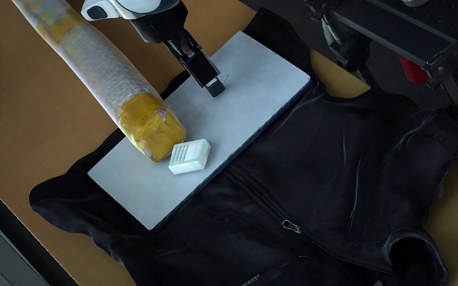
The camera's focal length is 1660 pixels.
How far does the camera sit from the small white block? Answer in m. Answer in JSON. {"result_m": 2.22}
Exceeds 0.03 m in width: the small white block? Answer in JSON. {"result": true}
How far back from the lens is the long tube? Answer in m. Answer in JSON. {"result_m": 2.51}
